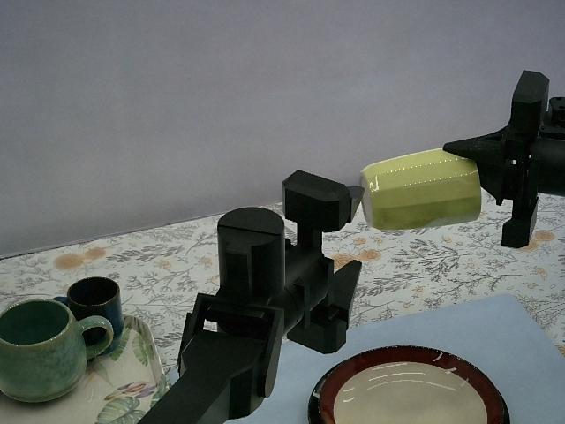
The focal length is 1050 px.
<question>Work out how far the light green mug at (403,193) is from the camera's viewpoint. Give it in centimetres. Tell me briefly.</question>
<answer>The distance between the lens and the light green mug at (403,193) is 108.6 cm.</answer>
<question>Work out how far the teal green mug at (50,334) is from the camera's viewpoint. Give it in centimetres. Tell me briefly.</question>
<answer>The distance between the lens and the teal green mug at (50,334) is 129.9 cm.</answer>
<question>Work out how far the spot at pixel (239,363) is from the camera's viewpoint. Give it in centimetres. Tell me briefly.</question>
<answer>The distance between the lens and the spot at pixel (239,363) is 83.9 cm.</answer>
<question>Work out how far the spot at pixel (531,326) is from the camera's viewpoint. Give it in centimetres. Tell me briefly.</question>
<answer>The distance between the lens and the spot at pixel (531,326) is 135.1 cm.</answer>
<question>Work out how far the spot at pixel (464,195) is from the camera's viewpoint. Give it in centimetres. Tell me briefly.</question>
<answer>The distance between the lens and the spot at pixel (464,195) is 109.1 cm.</answer>
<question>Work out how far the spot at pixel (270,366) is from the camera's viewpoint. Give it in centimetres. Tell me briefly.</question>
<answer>The distance between the lens and the spot at pixel (270,366) is 86.4 cm.</answer>
